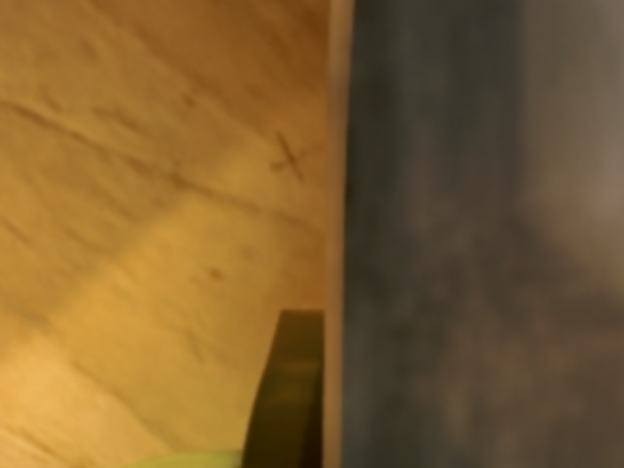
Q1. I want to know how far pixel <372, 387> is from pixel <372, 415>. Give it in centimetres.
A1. Roughly 0.2 centimetres.

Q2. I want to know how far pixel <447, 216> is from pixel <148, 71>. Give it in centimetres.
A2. Roughly 16.5 centimetres.

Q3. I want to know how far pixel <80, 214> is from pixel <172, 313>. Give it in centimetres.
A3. Roughly 2.8 centimetres.

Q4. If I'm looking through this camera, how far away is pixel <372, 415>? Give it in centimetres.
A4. Roughly 10.6 centimetres.

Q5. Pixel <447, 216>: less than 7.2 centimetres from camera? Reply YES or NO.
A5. NO.

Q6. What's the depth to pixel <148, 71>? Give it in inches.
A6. Roughly 10.2 inches.

